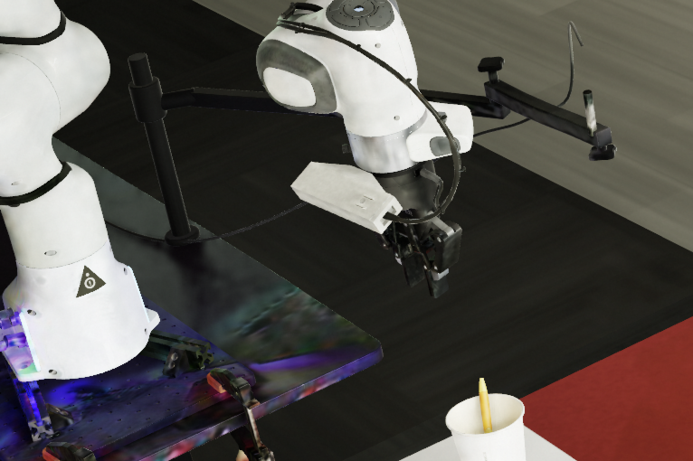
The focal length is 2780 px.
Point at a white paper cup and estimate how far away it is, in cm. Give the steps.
Location: (488, 456)
Edges: (458, 454), (524, 451)
Apparent size = √((524 - 458)² + (454 - 451)²) = 66 px
True size ≈ 7.3 cm
Depth = focal length × true size / apparent size = 2780 × 7.3 / 66 = 307.5 cm
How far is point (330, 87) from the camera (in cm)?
287.5
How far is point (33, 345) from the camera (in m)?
3.25
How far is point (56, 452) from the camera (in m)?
3.16
